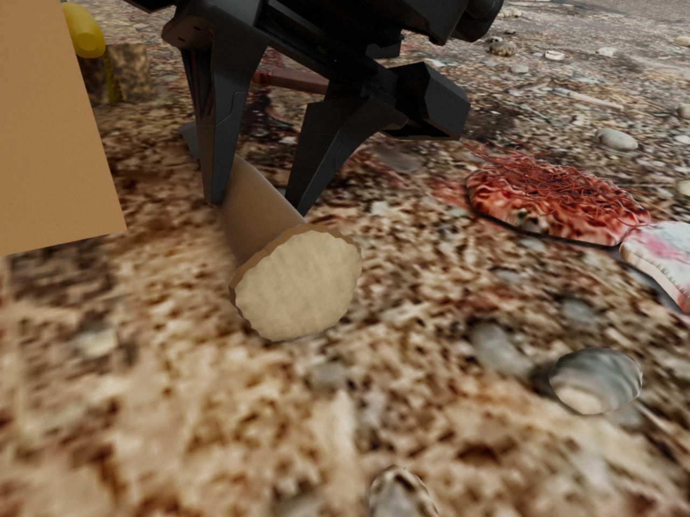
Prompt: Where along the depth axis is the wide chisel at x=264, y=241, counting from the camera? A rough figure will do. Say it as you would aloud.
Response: six inches

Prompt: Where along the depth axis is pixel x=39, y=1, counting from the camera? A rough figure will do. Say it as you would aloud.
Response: four inches

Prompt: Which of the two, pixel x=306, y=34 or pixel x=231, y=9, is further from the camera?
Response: pixel x=306, y=34

